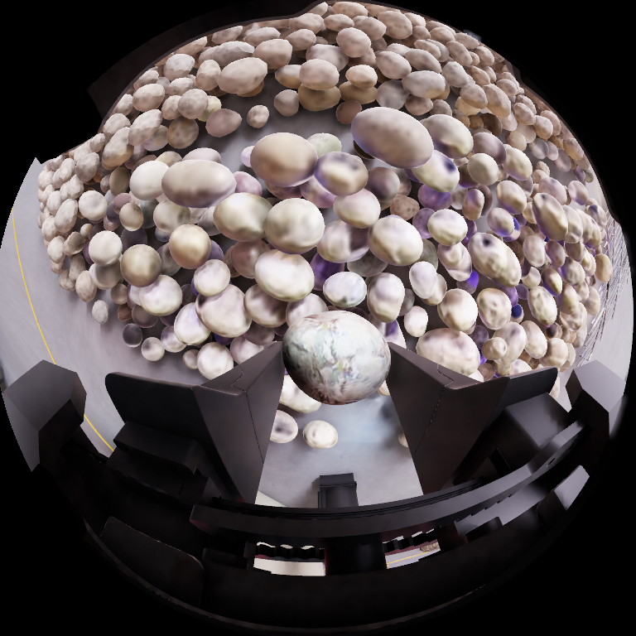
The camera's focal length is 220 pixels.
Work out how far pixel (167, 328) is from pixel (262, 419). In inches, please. 9.4 inches
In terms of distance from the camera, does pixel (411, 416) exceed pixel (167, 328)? no
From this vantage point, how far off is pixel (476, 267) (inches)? 8.1 inches
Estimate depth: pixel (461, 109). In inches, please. 6.3 inches
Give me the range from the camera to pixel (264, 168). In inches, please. 5.2 inches
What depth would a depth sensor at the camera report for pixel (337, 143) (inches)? 7.1 inches
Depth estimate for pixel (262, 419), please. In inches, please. 2.8 inches
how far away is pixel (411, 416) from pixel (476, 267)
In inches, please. 8.6 inches
